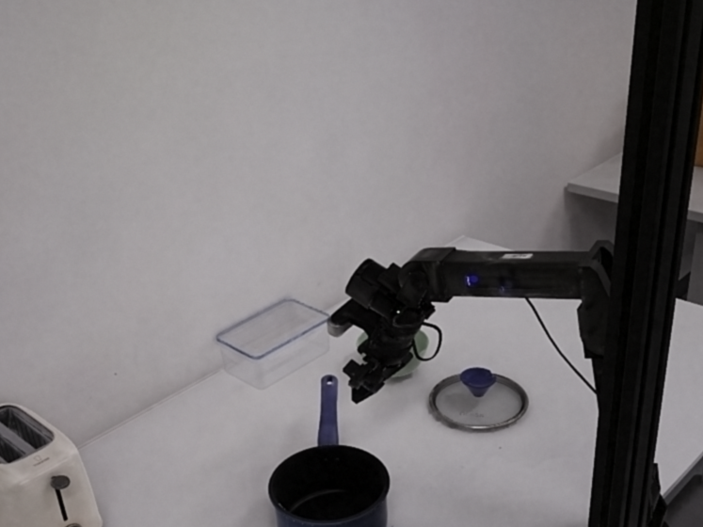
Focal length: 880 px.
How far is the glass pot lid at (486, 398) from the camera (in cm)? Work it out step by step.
Physical size ≈ 17.1 cm
Edges: (429, 398), (528, 398)
Size in pixels = 528 − 429 = 99 px
Depth = focal length × physical size ÷ size in pixels = 880 × 17.1 ÷ 99 = 152.0 cm
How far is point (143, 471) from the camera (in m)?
1.424
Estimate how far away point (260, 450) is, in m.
1.454
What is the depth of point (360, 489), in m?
1.328
